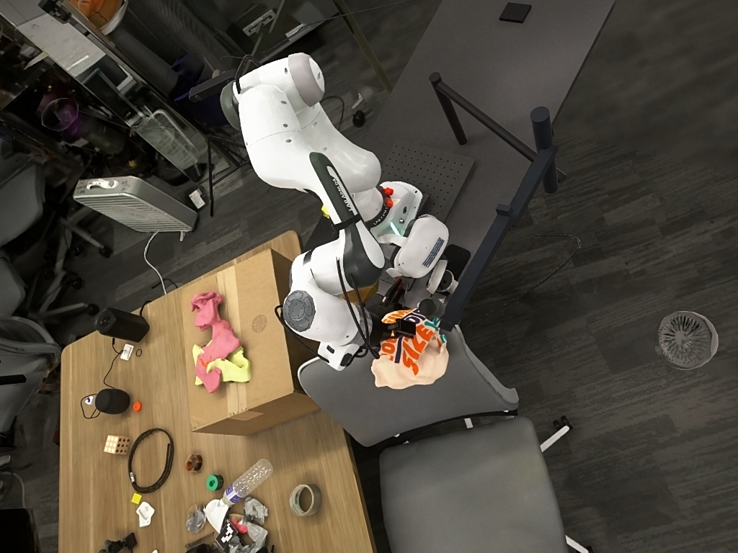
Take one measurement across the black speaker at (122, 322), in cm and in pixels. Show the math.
Physical size: about 10.8 cm
Edge pixels: (118, 338), (125, 311)
Size in pixels = sqrt((125 - 118)^2 + (338 - 311)^2) = 28 px
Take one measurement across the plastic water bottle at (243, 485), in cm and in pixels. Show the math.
Physical size: about 18.6 cm
Edge pixels: (224, 502), (270, 463)
Size in pixels = sqrt((270 - 224)^2 + (502 - 463)^2) = 60 px
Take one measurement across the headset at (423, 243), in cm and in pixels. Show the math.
Physical size: about 18.3 cm
Edge pixels: (389, 262), (448, 231)
Size in pixels = sqrt((448 - 389)^2 + (262 - 231)^2) = 67 px
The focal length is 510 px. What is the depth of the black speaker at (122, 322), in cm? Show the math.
Depth = focal length * physical size / size in pixels = 510 * 10.8 / 28 = 196.7 cm
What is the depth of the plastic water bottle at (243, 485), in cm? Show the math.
Depth = focal length * physical size / size in pixels = 510 * 18.6 / 60 = 158.1 cm
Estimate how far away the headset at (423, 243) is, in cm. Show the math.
Depth = focal length * physical size / size in pixels = 510 * 18.3 / 67 = 139.3 cm
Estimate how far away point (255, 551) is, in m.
1.529
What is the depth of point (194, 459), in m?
1.747
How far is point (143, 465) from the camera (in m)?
1.830
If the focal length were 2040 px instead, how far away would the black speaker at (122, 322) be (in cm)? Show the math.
Depth = focal length * physical size / size in pixels = 2040 * 10.8 / 28 = 786.9 cm
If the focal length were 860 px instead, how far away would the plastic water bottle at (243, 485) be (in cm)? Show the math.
Depth = focal length * physical size / size in pixels = 860 * 18.6 / 60 = 266.6 cm
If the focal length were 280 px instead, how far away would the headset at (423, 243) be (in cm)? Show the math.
Depth = focal length * physical size / size in pixels = 280 * 18.3 / 67 = 76.5 cm
